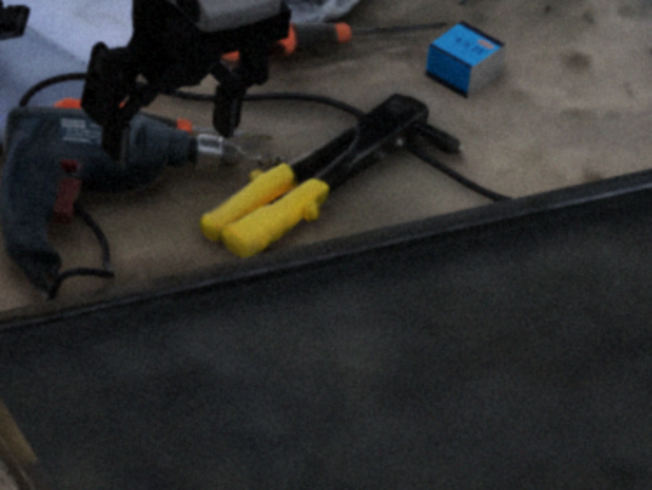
- From the camera, how far is the small blue box seen at (475, 68)? No need to be exact.
- 4.5 m.
- What's the camera depth reading for the yellow handled rivet gun seen at (232, 215)? No need to be exact.
- 4.4 m.
- What's the as-the-crow-flies distance from the blue grey power drill seen at (56, 159) to the small blue box seen at (475, 68)? No need to be exact.
- 0.4 m.
